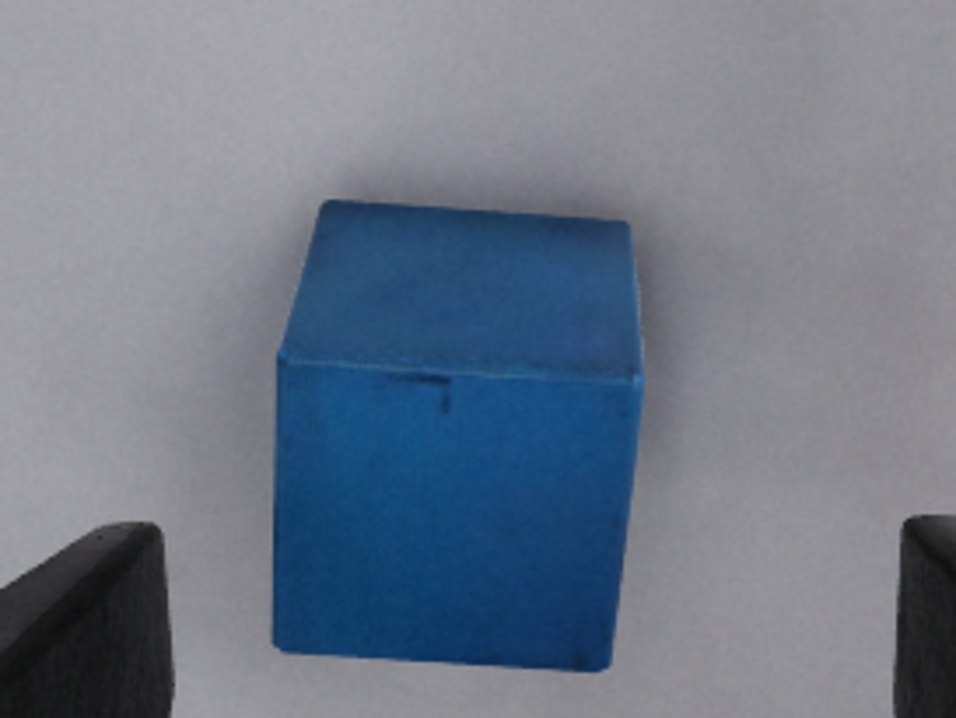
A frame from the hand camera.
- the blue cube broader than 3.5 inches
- Nope.
